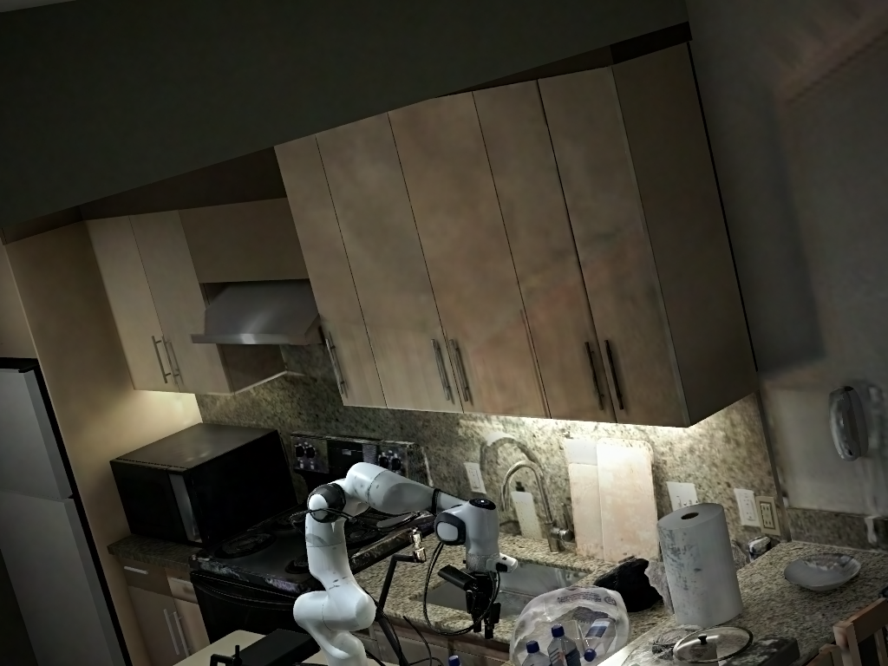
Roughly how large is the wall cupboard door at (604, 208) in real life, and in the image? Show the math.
Actual size ≈ 99.0 cm
Edge pixels: (574, 72), (653, 425)
Size in pixels = sqrt((653 - 574)^2 + (425 - 72)^2) = 362 px
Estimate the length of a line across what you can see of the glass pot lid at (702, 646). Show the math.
Actual size ≈ 20.0 cm
Edge pixels: (672, 652), (753, 636)
Size in pixels = sqrt((753 - 672)^2 + (652 - 636)^2) = 83 px
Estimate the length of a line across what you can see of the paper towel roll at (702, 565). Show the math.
Actual size ≈ 18.1 cm
Edge pixels: (666, 573), (733, 559)
Size in pixels = sqrt((733 - 666)^2 + (573 - 559)^2) = 68 px
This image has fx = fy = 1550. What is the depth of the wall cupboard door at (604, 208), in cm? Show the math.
Distance from the camera = focal length * actual size / size in pixels = 1550 * 99.0 / 362 = 423.9 cm
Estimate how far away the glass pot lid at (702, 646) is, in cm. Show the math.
Distance from the camera = focal length * actual size / size in pixels = 1550 * 20.0 / 83 = 373.5 cm
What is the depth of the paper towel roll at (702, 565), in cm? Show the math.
Distance from the camera = focal length * actual size / size in pixels = 1550 * 18.1 / 68 = 412.6 cm
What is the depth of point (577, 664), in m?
3.843
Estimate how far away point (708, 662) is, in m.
3.712
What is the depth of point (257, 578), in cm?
550.6
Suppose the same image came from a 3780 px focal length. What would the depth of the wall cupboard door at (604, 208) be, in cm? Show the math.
Distance from the camera = focal length * actual size / size in pixels = 3780 * 99.0 / 362 = 1033.8 cm
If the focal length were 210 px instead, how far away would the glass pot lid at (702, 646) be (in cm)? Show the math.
Distance from the camera = focal length * actual size / size in pixels = 210 * 20.0 / 83 = 50.6 cm
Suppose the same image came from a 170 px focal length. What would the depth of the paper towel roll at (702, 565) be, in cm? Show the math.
Distance from the camera = focal length * actual size / size in pixels = 170 * 18.1 / 68 = 45.3 cm
